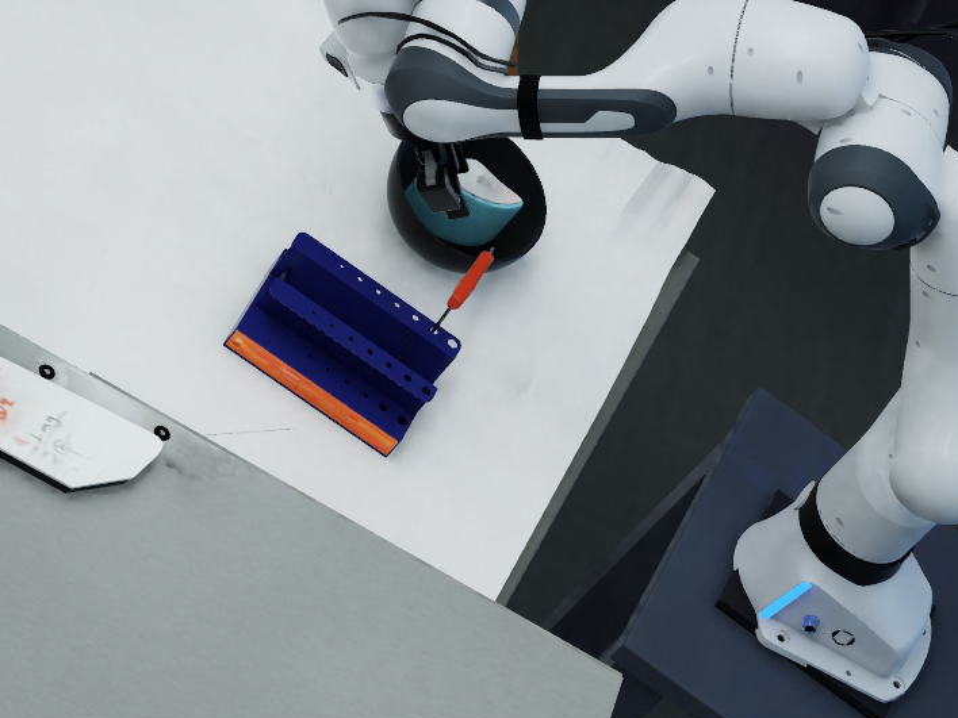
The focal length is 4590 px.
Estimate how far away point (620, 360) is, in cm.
458.3
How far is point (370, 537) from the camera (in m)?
4.052
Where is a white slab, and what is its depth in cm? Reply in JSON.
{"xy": [112, 448], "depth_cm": 393.7}
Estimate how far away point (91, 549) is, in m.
3.889
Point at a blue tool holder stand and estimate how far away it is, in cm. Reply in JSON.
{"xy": [299, 311], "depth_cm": 429.2}
